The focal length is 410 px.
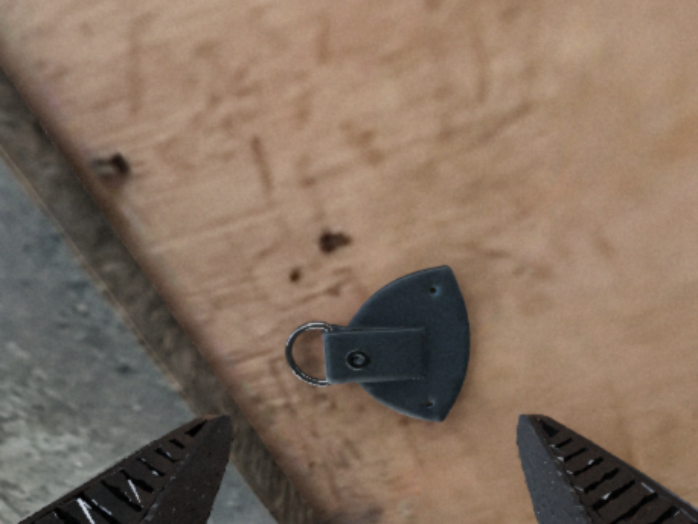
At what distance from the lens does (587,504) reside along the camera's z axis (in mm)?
66

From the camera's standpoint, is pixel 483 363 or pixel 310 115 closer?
pixel 310 115

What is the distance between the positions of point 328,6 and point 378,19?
0.036 feet

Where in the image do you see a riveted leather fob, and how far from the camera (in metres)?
(419,348), 0.116 metres

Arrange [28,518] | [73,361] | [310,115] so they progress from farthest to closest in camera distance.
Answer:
[73,361], [310,115], [28,518]

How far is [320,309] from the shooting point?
0.388 feet

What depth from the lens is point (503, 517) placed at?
14.9cm

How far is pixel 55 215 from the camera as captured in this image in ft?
0.322

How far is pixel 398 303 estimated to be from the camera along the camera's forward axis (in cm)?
11.1

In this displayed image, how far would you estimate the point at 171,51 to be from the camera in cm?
9.2

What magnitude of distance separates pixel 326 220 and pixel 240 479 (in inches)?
3.19

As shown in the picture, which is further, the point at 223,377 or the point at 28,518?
the point at 223,377

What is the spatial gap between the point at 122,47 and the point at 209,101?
0.068ft

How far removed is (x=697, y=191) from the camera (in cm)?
9.1

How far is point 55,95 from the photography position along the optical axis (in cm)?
9.9

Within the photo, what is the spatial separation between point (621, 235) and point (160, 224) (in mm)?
118

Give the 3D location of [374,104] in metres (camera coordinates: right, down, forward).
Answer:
(0.006, -0.036, 0.091)

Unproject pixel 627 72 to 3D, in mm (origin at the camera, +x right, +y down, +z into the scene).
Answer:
(62, -42, 81)
